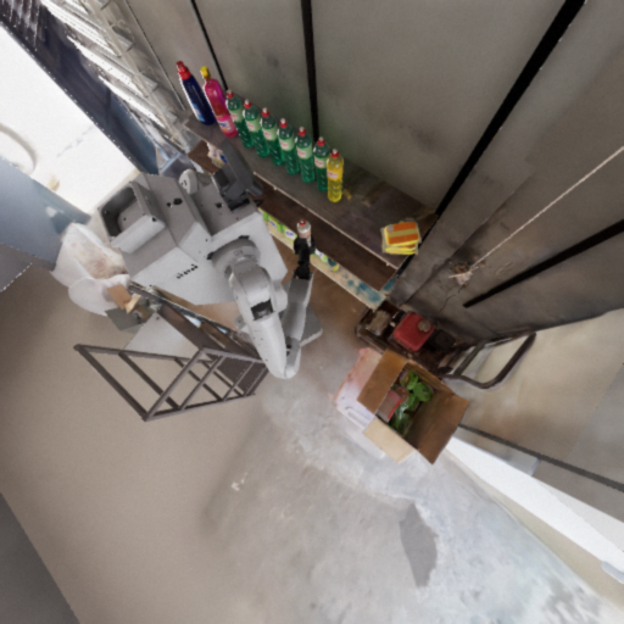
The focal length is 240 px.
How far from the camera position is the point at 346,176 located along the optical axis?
1120mm

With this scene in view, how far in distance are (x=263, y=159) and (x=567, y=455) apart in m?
1.546

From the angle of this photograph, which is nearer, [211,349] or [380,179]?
[211,349]

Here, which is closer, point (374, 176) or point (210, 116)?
point (374, 176)

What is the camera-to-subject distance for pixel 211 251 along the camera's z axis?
2.376ft

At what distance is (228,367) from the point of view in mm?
2034

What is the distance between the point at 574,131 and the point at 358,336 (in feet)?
5.469

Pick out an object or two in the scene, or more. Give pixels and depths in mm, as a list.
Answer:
- brown cardboard box (425,427): 1316 mm
- green dish soap bottle (300,141): 930 mm

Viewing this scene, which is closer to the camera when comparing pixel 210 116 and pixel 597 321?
pixel 597 321

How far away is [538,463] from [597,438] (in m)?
0.166

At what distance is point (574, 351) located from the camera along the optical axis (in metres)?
0.861

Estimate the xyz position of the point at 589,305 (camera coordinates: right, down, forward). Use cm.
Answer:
(104.8, -2.5, 91.6)

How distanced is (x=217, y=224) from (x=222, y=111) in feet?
2.643

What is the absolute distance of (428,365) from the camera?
163.8 centimetres

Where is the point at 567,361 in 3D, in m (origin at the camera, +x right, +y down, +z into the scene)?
(0.904, 0.175, 0.858)

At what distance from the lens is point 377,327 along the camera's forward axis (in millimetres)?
1945

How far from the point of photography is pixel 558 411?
74.8cm

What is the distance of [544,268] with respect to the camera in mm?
906
